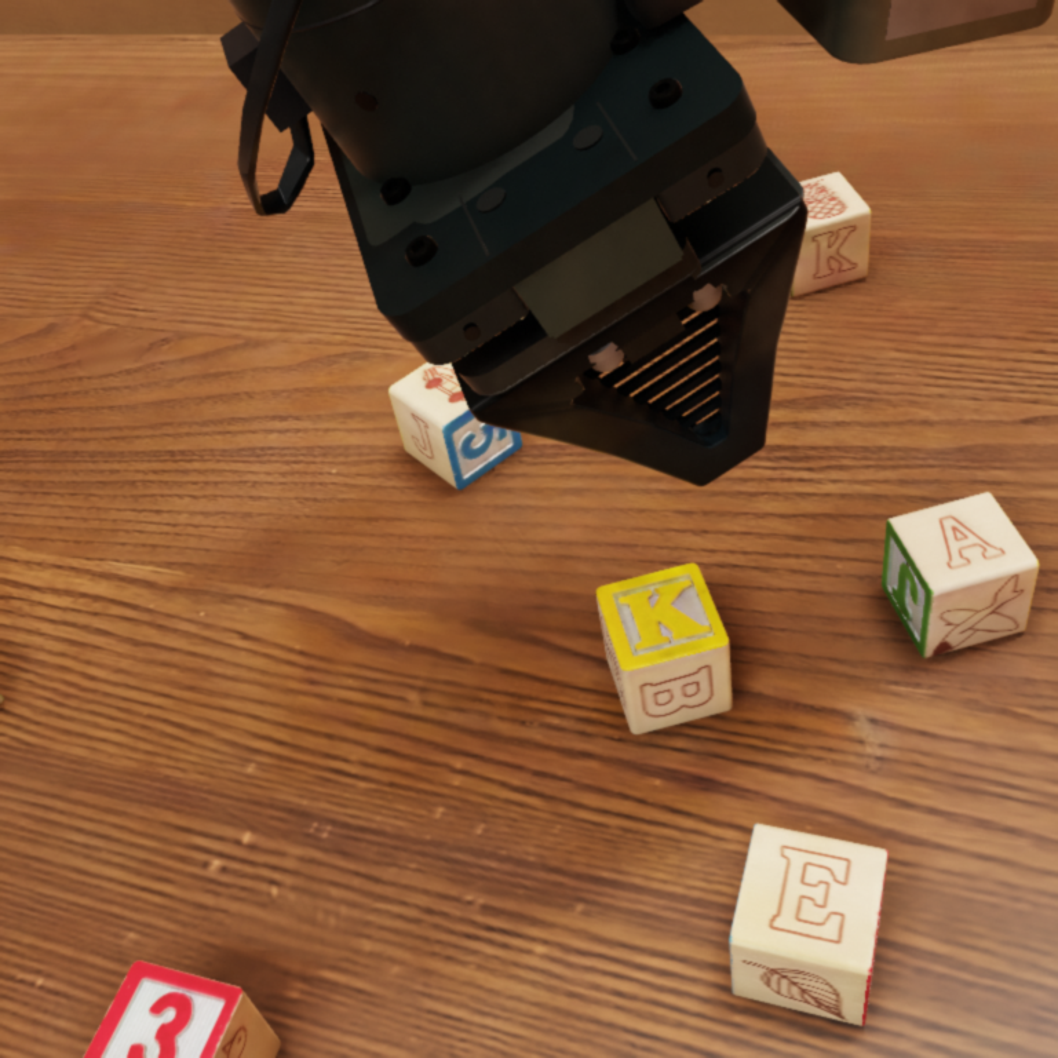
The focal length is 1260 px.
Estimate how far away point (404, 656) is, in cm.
38.0
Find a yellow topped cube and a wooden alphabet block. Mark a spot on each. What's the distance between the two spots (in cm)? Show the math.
Yellow topped cube: at (667, 609), depth ≈ 33.8 cm
Wooden alphabet block: at (790, 911), depth ≈ 27.6 cm
Difference across the image ≈ 6.5 cm
Depth difference = 33.8 - 27.6 = 6.2 cm
Distance = √(difference across the image² + depth difference²) = √(6.5² + 6.2²) = 9.0 cm
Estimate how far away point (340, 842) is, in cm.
33.9
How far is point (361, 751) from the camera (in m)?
0.359
